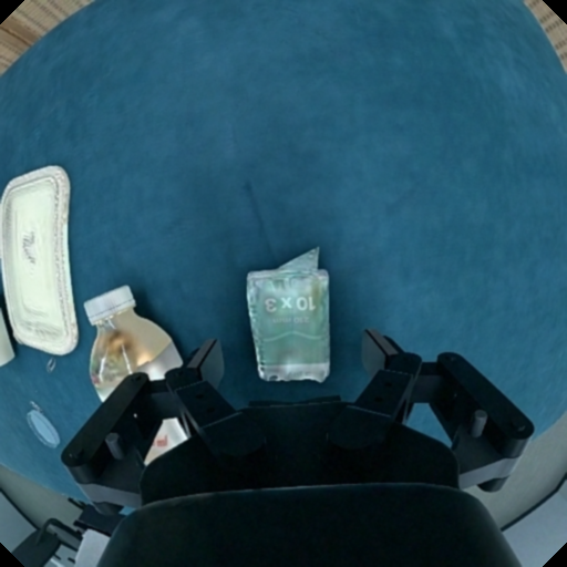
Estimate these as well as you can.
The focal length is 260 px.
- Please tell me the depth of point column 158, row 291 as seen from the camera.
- ~183 millimeters
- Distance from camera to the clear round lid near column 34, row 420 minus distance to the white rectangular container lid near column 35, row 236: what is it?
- ~47 millimeters
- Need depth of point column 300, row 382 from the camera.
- ~196 millimeters
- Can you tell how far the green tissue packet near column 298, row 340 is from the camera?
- ~167 millimeters
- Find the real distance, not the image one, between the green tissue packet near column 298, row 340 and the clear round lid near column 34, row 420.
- ~397 millimeters
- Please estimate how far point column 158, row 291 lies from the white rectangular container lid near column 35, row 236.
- ~152 millimeters
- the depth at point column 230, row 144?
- ~164 millimeters
